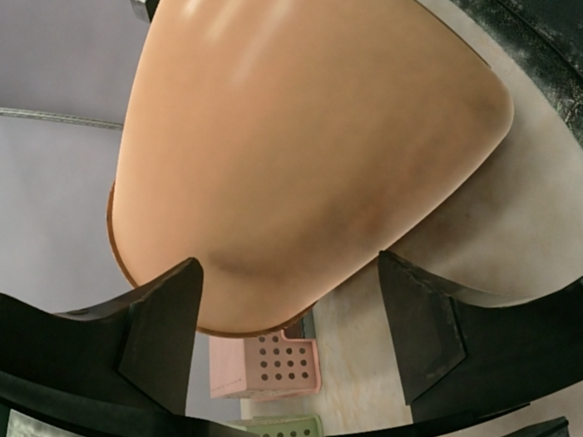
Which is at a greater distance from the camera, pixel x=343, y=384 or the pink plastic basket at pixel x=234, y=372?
The pink plastic basket at pixel x=234, y=372.

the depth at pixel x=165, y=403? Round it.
3 in.

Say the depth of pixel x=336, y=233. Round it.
5 in.

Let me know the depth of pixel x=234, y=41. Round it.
3 in.

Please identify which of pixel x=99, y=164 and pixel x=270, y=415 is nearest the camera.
Pixel x=270, y=415.

